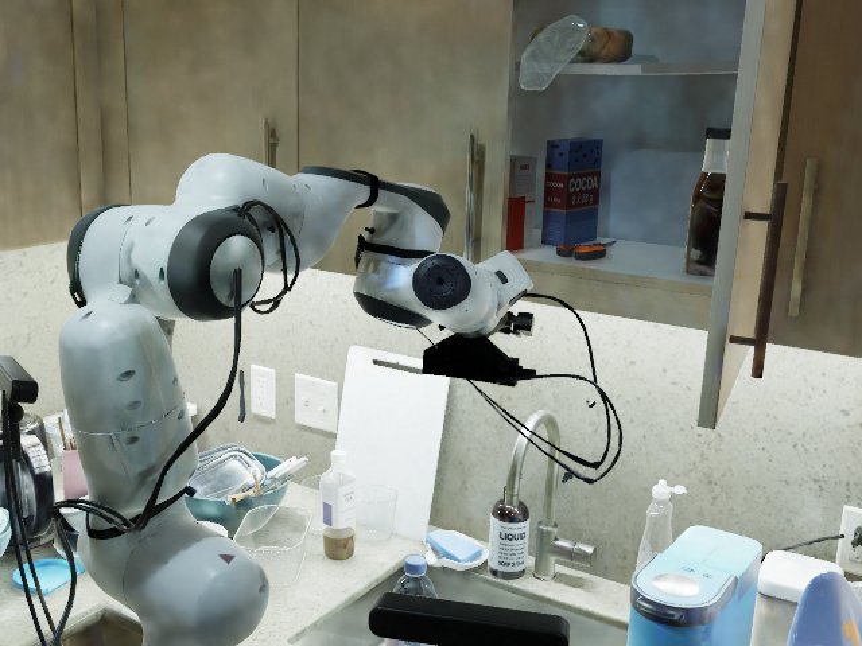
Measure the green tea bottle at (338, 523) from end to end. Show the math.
Real span: about 19.7 cm
Endpoints: (338, 462), (338, 561)
Span in the image = 561 - 462 = 99 px
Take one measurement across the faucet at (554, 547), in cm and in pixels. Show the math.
Real span: about 11.0 cm
Endpoints: (551, 580), (557, 525)
Span in the image = sqrt((557 - 551)^2 + (580 - 525)^2) = 55 px
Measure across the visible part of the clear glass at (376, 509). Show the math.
Real span: about 12.6 cm
Endpoints: (376, 484), (376, 545)
Span in the image = 545 - 484 = 61 px
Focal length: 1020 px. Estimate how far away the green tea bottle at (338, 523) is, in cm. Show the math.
Depth = focal length * real span / span in the image = 1020 * 19.7 / 99 = 203.0 cm
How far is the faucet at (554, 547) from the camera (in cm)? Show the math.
Depth = focal length * real span / span in the image = 1020 * 11.0 / 55 = 204.0 cm
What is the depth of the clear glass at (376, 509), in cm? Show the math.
Depth = focal length * real span / span in the image = 1020 * 12.6 / 61 = 210.7 cm
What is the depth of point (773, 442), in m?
1.735
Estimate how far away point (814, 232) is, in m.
1.351
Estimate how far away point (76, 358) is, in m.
0.937
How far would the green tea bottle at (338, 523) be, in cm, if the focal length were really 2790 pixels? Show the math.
Depth = focal length * real span / span in the image = 2790 * 19.7 / 99 = 555.2 cm
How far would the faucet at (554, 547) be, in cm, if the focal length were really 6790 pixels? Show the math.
Depth = focal length * real span / span in the image = 6790 * 11.0 / 55 = 1358.0 cm
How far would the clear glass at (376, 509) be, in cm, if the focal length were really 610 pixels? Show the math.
Depth = focal length * real span / span in the image = 610 * 12.6 / 61 = 126.0 cm
